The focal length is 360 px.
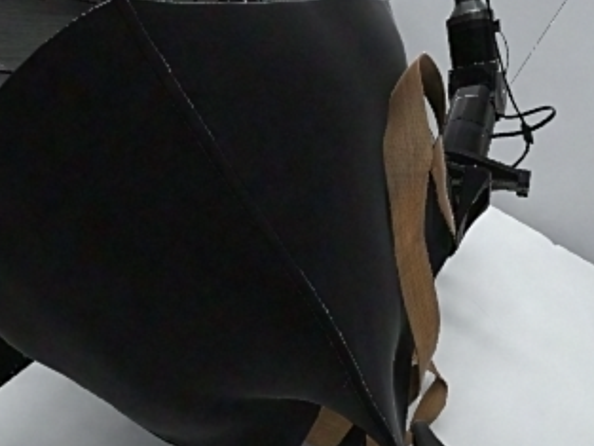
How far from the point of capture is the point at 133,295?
123 mm

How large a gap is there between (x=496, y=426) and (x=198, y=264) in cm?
34.9

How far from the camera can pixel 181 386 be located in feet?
0.503

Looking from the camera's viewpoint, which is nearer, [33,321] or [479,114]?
[33,321]

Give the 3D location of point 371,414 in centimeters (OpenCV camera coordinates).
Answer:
(3.0, 6.6, 13.0)

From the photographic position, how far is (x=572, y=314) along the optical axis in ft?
1.697

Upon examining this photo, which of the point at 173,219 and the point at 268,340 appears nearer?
the point at 173,219

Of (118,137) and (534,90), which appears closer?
(118,137)

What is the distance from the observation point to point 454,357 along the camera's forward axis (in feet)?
1.210

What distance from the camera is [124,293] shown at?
12.4cm

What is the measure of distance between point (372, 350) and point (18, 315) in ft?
0.392

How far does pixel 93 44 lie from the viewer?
0.087 metres

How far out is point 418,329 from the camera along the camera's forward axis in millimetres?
173

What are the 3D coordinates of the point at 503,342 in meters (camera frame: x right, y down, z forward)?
(0.263, 0.148, 0.411)

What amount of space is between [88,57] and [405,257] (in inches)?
5.31

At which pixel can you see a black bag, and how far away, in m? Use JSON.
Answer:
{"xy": [268, 264], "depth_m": 0.103}

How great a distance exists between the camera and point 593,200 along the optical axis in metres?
0.683

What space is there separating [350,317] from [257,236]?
1.80 inches
